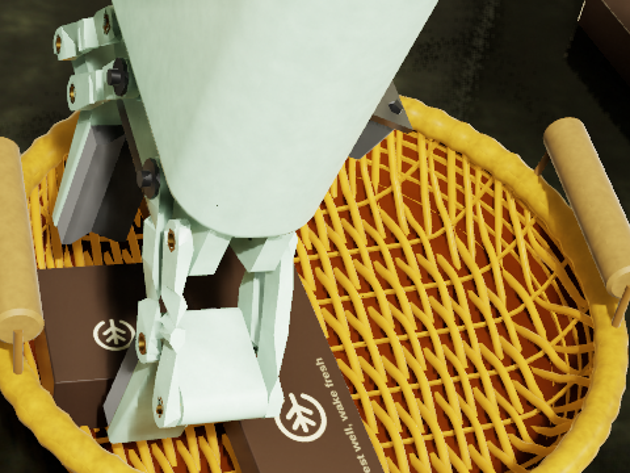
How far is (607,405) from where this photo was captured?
1.625 feet

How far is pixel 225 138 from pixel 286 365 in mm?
146

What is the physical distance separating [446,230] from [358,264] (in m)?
0.036

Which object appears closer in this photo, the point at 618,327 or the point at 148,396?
the point at 148,396

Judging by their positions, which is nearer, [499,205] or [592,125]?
[499,205]

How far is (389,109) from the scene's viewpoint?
43.5 cm

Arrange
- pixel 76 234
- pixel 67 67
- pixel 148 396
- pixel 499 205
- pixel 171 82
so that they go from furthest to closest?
pixel 67 67
pixel 499 205
pixel 76 234
pixel 148 396
pixel 171 82

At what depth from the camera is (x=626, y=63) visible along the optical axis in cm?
68.7

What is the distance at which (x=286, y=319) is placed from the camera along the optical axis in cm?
42.2

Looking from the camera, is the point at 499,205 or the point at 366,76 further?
the point at 499,205

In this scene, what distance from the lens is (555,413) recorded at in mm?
532

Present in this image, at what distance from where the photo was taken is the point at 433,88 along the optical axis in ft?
2.184

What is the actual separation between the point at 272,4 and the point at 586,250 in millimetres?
235

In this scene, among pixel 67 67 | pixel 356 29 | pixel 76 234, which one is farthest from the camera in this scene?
pixel 67 67

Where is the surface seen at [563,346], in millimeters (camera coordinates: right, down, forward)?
(83, 37, 547)

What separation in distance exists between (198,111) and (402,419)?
18.7 cm

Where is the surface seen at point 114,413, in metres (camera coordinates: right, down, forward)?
(-0.058, 0.051, 0.467)

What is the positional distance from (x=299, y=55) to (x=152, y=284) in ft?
0.330

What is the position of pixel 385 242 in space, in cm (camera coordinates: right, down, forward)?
(2.5, 0.2, 58.9)

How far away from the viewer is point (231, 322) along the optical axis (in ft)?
1.428

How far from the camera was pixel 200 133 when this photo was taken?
1.229 ft

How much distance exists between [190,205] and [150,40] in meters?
0.044

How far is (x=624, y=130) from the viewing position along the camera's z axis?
0.668 metres
